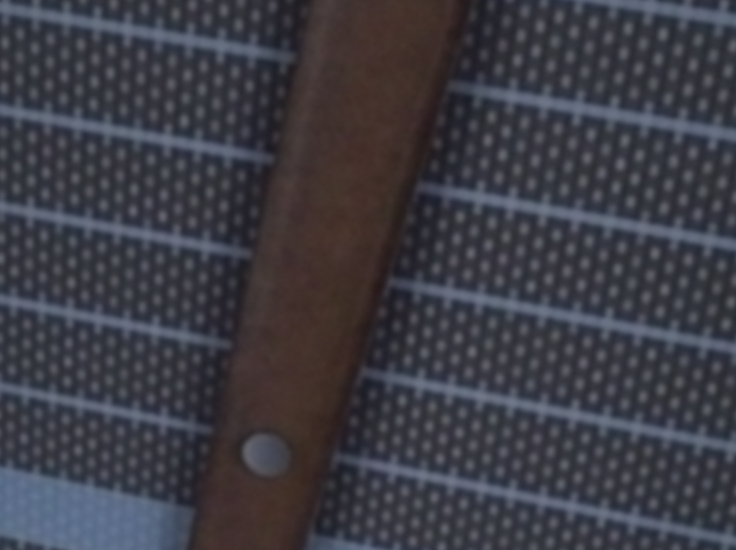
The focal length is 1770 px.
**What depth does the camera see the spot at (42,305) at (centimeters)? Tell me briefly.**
Estimated at 22 cm.

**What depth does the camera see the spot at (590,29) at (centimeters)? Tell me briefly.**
Estimated at 20 cm.

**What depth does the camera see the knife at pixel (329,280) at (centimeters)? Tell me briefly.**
Estimated at 20 cm.

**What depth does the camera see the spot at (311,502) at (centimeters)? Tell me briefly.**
Estimated at 21 cm.

